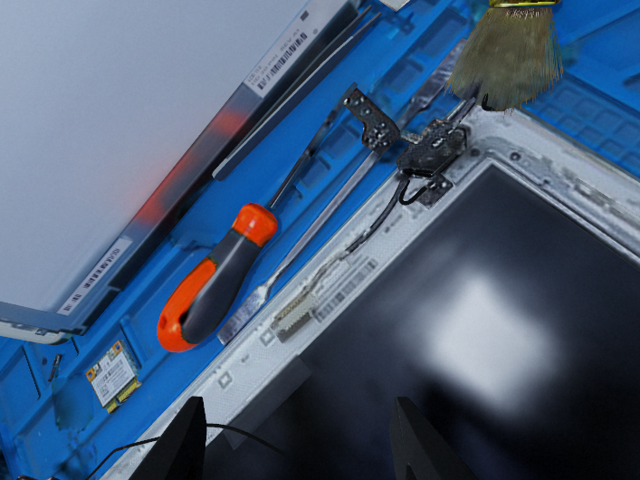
[INFO] the spot at pixel <629, 87> compared to the metal spudger at <251, 302>, nearer: spot at pixel <629, 87>
[INFO] the spot at pixel <468, 56> distance from viewpoint (m): 0.157
[INFO] depth offset the wifi card at <121, 365> relative to the orange screwdriver at <225, 270> (m): 0.034
[INFO] depth at the long thin strip at <253, 139> (m): 0.201
[INFO] depth to the paint brush at <523, 67> (m): 0.148
[INFO] the spot at pixel <144, 52> range from camera (m): 0.158
